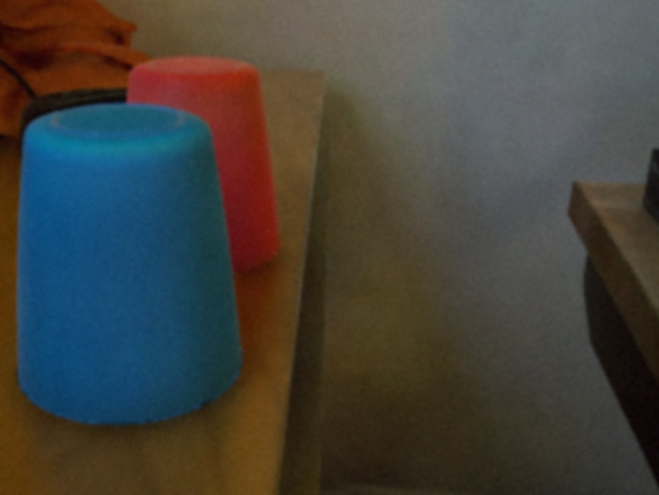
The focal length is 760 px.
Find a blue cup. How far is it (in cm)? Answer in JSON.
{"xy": [109, 250], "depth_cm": 21.0}
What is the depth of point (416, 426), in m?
1.012
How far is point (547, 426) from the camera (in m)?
0.985
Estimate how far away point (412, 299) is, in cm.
94.7
